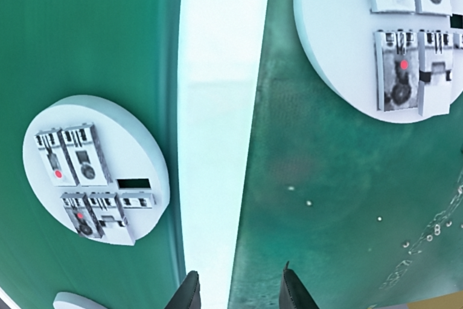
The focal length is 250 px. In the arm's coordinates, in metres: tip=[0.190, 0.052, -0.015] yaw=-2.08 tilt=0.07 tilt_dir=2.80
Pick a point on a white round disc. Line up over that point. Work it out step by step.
White round disc: pixel (80, 127)
Where the gripper would land: (241, 191)
Error right in the image ~ -0.083 m
Error up in the image ~ 0.049 m
Image right, in the arm's axes = (cos(yaw), sin(yaw)) = (cos(-2.08), sin(-2.08)) = (-0.487, -0.873)
Image up, in the arm's axes = (-sin(yaw), cos(yaw)) = (0.873, -0.487)
Move = error right * image right + error up * image up = -0.083 * (-0.487, -0.873) + 0.049 * (0.873, -0.487) = (0.083, 0.049) m
Goal = tip + move = (0.190, 0.052) + (0.083, 0.049) = (0.273, 0.101) m
Length of the move = sqrt(0.083**2 + 0.049**2) = 0.096 m
Lined up before moving (within 0.02 m)? 0.096 >= 0.02, so no
